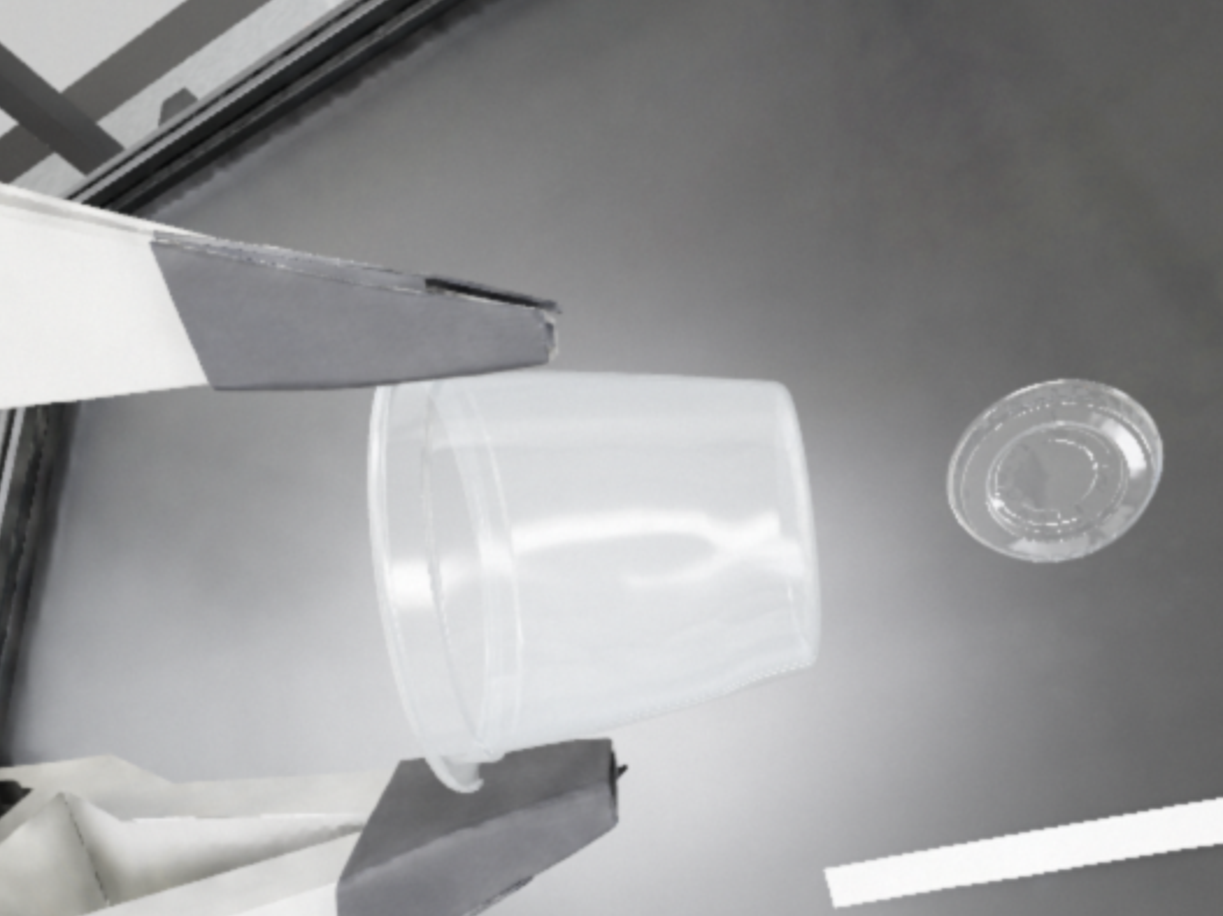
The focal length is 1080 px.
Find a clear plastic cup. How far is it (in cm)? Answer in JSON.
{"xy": [494, 514], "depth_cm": 8.8}
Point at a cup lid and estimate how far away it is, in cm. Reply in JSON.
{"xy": [1093, 456], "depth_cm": 25.5}
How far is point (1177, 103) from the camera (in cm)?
28.3
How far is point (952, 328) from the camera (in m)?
0.293
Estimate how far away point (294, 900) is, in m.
0.097
